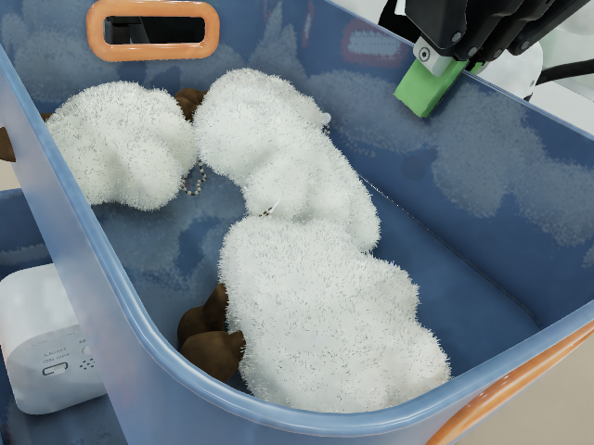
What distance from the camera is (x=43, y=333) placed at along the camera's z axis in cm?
22.4

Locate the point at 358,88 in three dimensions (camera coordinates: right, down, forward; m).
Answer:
(0.038, -0.083, 0.301)

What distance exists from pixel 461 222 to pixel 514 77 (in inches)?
20.06

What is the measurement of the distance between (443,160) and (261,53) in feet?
0.519

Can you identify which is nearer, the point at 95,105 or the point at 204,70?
the point at 95,105

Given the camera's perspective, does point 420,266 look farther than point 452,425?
Yes

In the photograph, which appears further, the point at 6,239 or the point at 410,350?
the point at 6,239

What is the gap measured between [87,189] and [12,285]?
0.080 m

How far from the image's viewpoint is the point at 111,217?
232mm

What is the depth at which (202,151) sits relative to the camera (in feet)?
0.679

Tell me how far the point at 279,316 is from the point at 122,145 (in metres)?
0.115

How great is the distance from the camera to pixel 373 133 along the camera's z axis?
29.7 centimetres

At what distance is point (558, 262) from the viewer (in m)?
0.221

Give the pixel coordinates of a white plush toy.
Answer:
[349, 321]

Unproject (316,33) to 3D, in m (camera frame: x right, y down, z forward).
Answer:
(0.013, -0.126, 0.323)

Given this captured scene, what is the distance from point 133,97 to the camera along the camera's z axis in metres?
0.244

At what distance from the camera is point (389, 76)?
0.279 metres

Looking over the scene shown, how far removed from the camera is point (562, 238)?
8.55 inches
